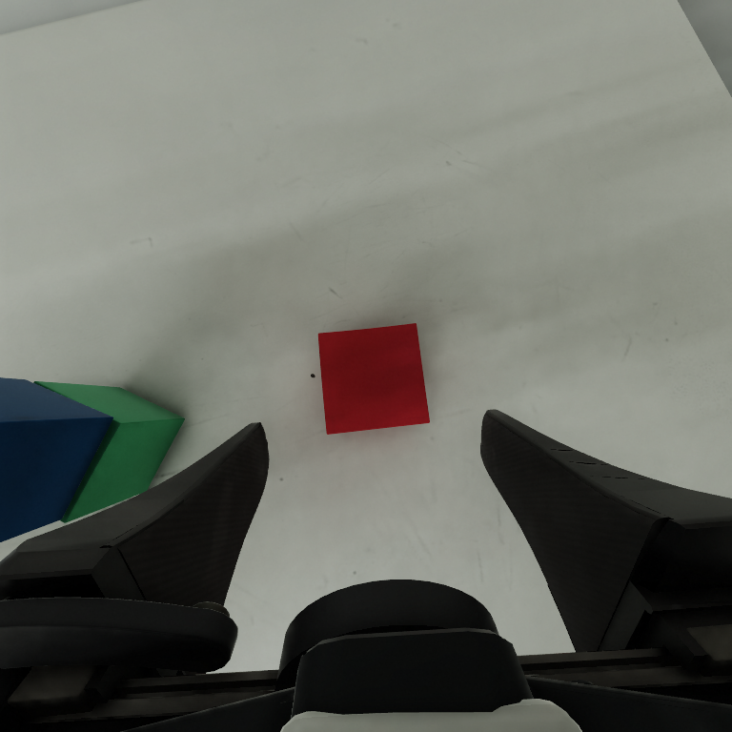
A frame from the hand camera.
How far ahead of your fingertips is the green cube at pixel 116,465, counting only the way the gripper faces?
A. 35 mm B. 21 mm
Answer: B
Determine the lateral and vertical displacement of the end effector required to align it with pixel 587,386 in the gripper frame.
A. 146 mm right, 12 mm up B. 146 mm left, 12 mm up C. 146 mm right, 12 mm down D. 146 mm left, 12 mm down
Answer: C
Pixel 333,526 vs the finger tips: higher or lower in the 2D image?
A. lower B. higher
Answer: A
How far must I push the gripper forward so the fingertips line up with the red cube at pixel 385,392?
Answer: 25 mm
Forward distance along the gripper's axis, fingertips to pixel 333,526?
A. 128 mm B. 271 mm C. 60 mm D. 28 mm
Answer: D
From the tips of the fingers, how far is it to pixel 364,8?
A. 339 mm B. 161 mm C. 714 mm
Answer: A
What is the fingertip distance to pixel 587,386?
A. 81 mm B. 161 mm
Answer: B
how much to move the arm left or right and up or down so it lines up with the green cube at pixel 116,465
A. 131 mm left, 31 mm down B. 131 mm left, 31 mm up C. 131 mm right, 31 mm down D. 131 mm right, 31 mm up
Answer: A
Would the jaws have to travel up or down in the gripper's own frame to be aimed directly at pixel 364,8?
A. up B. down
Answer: A
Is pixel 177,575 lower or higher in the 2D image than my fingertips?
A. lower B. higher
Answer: A
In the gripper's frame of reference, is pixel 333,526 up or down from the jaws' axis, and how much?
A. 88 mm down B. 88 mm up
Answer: A
